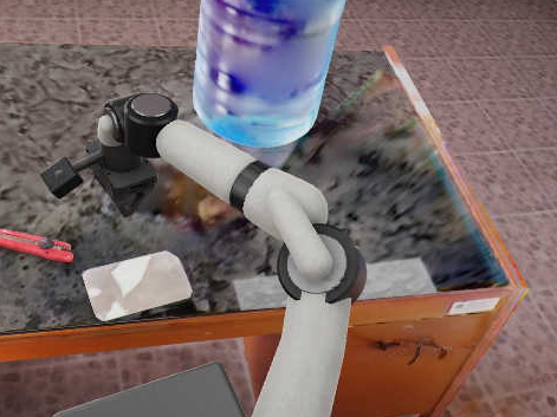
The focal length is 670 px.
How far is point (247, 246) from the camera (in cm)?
113.9
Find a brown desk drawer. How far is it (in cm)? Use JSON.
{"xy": [445, 334], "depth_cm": 125.2}
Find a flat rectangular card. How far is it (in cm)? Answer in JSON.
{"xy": [133, 293], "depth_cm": 102.8}
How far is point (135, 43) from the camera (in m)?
2.786
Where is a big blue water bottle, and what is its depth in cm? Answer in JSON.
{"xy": [260, 2], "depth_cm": 107.7}
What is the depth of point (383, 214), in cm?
125.4
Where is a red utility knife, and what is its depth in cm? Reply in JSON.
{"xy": [0, 235], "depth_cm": 105.1}
